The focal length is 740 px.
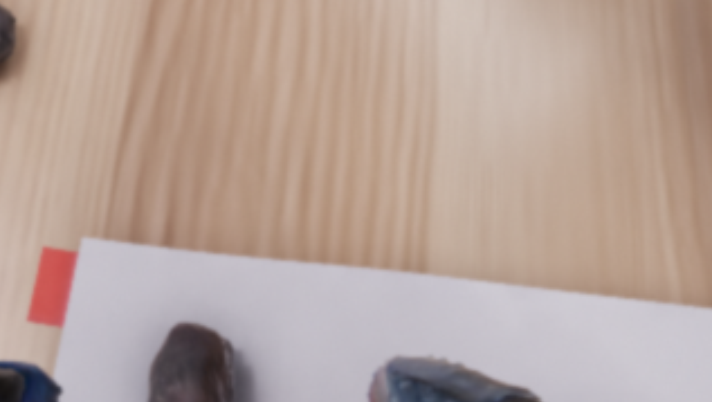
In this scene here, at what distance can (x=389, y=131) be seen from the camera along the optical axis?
0.198 meters

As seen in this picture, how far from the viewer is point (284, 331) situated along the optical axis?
0.567 feet

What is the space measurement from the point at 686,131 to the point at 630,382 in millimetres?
70

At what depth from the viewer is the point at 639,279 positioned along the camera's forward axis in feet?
0.637

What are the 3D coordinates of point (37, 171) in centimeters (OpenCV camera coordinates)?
(-8.2, -0.8, 18.0)

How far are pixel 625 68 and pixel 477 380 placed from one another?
150 millimetres

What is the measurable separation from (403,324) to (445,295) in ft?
0.041

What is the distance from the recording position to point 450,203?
0.194 meters

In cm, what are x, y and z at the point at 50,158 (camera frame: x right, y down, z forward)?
(-7.9, -1.1, 18.1)

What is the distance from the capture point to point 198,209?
18.3cm

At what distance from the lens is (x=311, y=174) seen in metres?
0.191

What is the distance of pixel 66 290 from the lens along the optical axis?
0.559 ft

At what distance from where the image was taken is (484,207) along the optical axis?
0.195 meters

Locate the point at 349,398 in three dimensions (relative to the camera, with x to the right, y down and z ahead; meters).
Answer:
(-0.002, 0.045, 0.170)

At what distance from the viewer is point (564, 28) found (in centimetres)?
21.7
